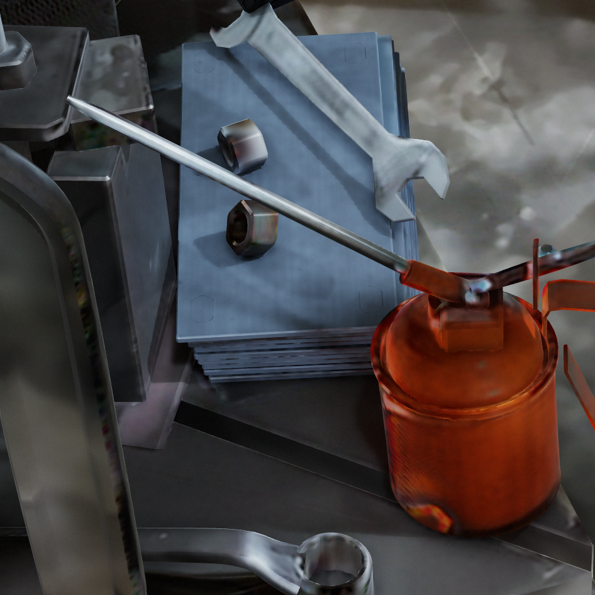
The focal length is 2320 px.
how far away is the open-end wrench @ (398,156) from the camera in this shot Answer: 101.4 centimetres
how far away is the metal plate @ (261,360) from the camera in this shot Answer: 98.8 centimetres
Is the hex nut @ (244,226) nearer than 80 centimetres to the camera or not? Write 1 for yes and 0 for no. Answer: 0
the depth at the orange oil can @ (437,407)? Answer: 88.0 centimetres
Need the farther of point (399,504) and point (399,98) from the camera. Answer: point (399,98)
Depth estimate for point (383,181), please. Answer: 101.6 centimetres
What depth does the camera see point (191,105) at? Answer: 108.3 centimetres
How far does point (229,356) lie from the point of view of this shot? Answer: 98.6 centimetres
